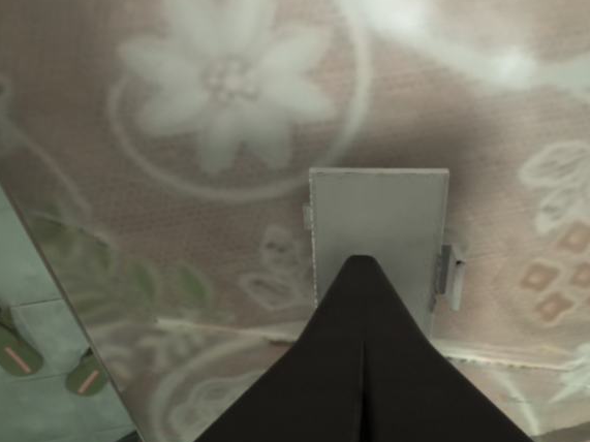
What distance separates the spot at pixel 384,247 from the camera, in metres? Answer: approx. 0.100 m
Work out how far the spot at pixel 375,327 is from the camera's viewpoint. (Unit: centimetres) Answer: approx. 6.6 cm
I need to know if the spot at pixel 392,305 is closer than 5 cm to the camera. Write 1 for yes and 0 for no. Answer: 0
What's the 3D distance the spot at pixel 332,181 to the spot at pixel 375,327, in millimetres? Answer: approx. 33 mm
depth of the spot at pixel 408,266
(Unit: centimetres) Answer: approx. 10.2 cm
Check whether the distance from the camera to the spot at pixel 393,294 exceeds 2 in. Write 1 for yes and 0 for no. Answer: 1
